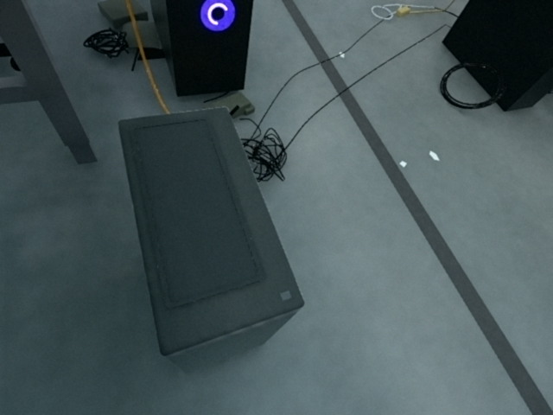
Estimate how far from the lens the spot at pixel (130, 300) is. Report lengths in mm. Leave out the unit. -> 896
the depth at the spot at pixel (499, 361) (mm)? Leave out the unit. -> 993
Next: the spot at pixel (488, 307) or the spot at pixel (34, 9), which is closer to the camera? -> spot at pixel (488, 307)
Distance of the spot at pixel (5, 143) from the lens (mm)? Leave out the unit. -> 1072
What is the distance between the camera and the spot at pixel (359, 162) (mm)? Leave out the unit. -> 1308
